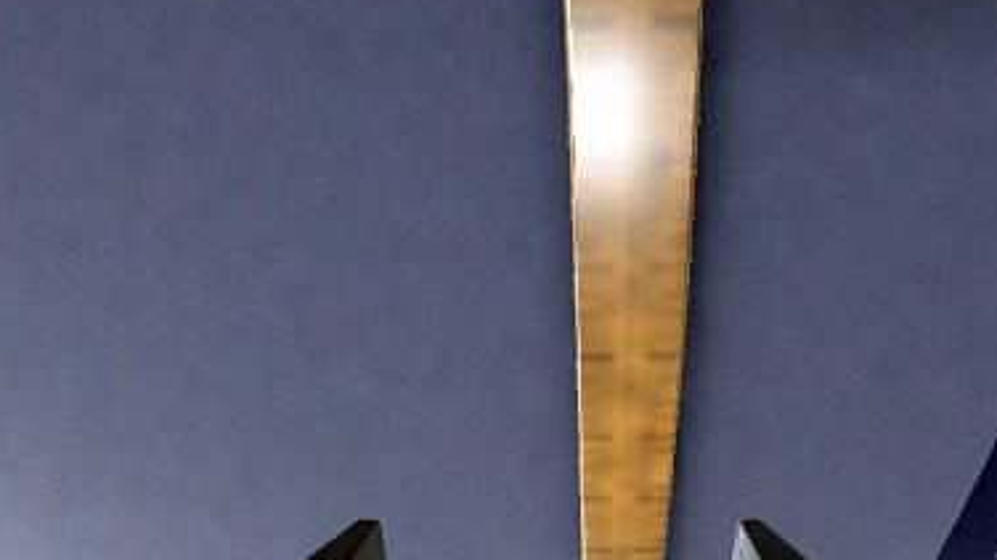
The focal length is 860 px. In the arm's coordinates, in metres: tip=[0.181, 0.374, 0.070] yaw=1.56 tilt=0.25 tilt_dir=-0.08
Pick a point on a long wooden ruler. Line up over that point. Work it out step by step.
Long wooden ruler: at (627, 370)
Spot straight below the gripper: (571, 229)
Offset right in the image ≈ 0.012 m
Offset up in the image ≈ -0.034 m
Image right, in the arm's axes = (cos(yaw), sin(yaw)) = (cos(1.56), sin(1.56)) = (0.011, 1.000)
Image up, in the arm's axes = (-sin(yaw), cos(yaw)) = (-1.000, 0.011)
Move = offset right × image right + offset up × image up = 0.012 × (0.011, 1.000) + (-0.034) × (-1.000, 0.011) = (0.034, 0.012) m
New position = tip + move = (0.181, 0.374) + (0.034, 0.012) = (0.215, 0.386) m
Distance to move = √(0.034² + 0.012²) = 0.036 m
Lined up before the move (within 0.02 m)? 0.036 ≥ 0.02, so no
